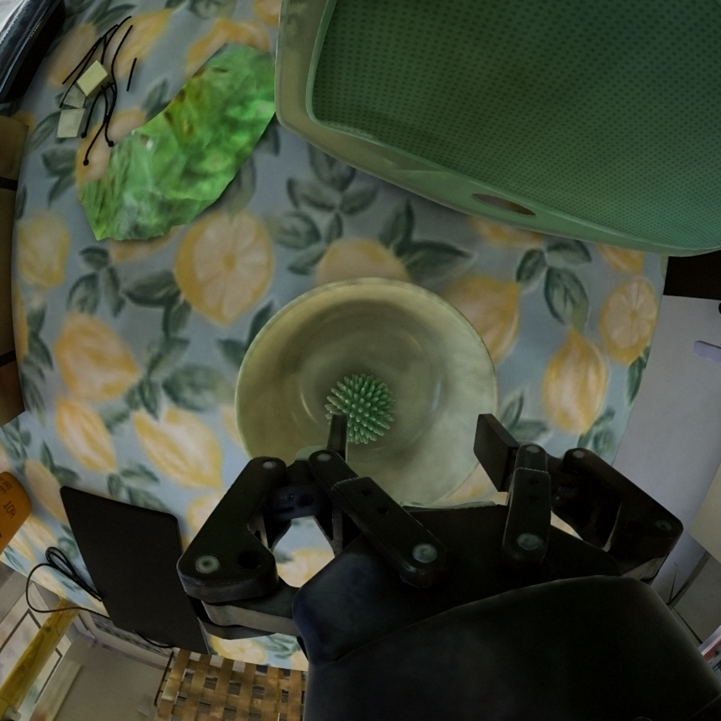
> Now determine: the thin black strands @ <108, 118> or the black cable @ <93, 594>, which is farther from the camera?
the black cable
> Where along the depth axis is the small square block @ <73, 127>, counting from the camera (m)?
roughly 0.183 metres
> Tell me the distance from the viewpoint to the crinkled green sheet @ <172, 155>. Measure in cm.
roughly 19.3 centimetres
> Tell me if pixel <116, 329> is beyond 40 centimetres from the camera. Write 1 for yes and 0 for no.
0
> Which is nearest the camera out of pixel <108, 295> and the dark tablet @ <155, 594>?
pixel <108, 295>
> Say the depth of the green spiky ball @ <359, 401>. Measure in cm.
roughly 21.0 centimetres
